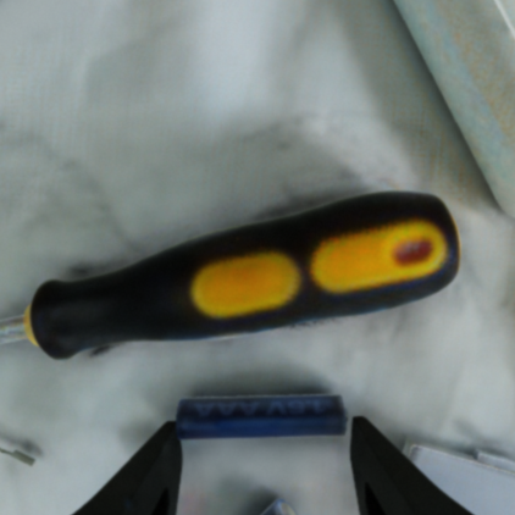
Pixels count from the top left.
object length the dark blue battery near (198, 410) = 4.3 cm.
